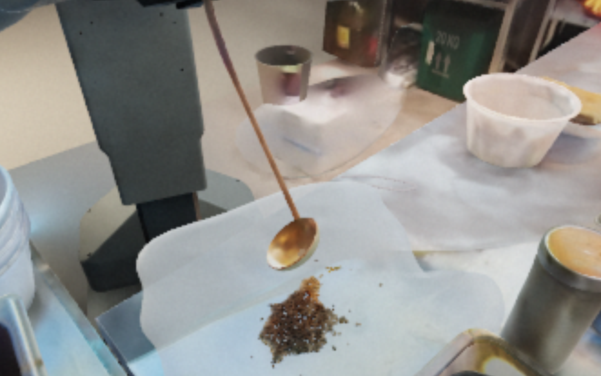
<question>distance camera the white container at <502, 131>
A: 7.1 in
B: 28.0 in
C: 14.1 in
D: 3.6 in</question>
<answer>B</answer>
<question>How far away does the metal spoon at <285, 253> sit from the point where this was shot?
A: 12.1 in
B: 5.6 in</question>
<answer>A</answer>
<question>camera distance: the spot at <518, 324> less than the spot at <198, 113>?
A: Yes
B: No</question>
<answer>A</answer>
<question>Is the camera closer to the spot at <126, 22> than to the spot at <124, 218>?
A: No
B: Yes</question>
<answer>B</answer>
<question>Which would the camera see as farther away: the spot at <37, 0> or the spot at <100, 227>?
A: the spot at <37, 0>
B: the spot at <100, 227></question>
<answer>B</answer>
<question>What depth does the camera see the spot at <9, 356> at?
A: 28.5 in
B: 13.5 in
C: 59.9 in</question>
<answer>B</answer>
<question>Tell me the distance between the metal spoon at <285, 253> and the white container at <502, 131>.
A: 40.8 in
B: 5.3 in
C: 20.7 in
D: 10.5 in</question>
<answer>C</answer>
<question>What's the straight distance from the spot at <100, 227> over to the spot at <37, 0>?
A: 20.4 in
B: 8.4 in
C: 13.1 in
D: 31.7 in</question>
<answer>D</answer>
